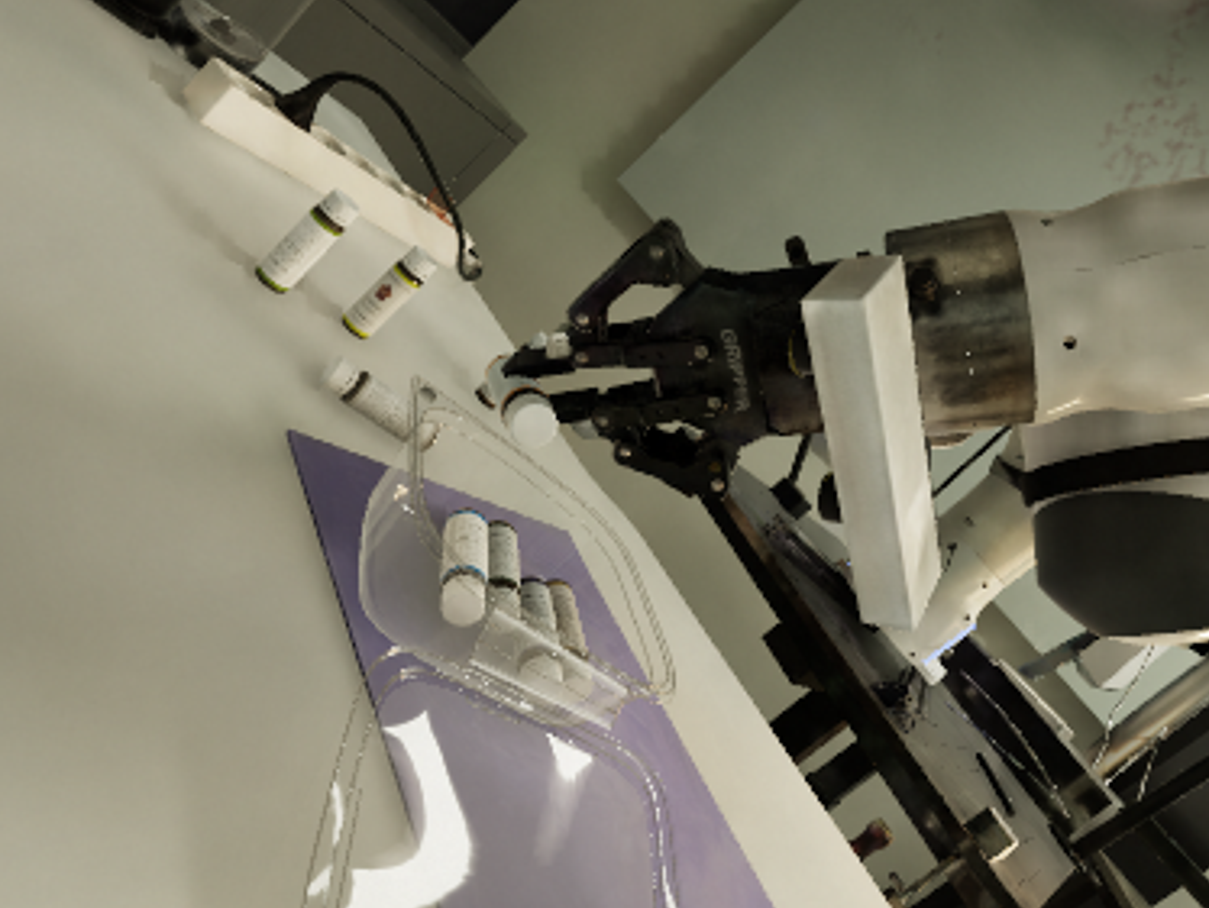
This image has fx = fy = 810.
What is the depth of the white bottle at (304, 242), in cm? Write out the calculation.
Physical size ≈ 6.2 cm
Edge pixels: (263, 284), (329, 218)
Size in the image = √((329 − 263)² + (284 − 218)²) = 93 px
Distance = focal length × physical size / size in the image = 810 × 6.2 / 93 = 54.0 cm
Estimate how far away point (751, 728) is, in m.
0.654
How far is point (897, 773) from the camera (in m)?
0.804
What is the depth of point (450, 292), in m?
0.865
